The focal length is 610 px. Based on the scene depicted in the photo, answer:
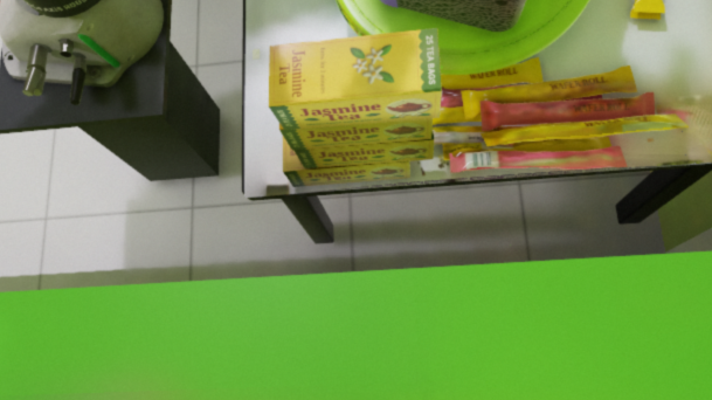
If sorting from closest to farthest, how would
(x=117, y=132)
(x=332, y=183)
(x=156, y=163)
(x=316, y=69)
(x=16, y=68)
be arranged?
(x=316, y=69) → (x=332, y=183) → (x=16, y=68) → (x=117, y=132) → (x=156, y=163)

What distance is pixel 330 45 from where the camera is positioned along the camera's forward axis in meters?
0.504

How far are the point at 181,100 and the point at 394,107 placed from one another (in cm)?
56.2

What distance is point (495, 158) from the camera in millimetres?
674

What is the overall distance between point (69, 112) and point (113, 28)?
12.9 centimetres

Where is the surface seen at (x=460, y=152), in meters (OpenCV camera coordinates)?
(0.116, -0.053, 0.693)

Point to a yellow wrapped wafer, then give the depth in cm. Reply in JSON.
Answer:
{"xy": [543, 130], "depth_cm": 66.4}

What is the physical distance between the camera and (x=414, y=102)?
1.647 feet

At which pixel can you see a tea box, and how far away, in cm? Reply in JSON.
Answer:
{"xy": [373, 151], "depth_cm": 62.5}

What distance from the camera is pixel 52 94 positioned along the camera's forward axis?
781 mm

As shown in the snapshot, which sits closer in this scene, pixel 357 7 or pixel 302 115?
pixel 302 115

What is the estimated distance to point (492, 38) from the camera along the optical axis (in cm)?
68.3

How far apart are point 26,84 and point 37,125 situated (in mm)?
70

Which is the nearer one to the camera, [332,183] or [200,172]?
[332,183]

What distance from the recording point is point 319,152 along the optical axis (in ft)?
2.045

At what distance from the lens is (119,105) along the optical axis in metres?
0.766

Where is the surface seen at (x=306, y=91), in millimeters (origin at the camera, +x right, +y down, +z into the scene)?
(-40, -88, 495)

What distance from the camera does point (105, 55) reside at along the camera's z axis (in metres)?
0.745

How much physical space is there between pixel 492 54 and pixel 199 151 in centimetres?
55.6
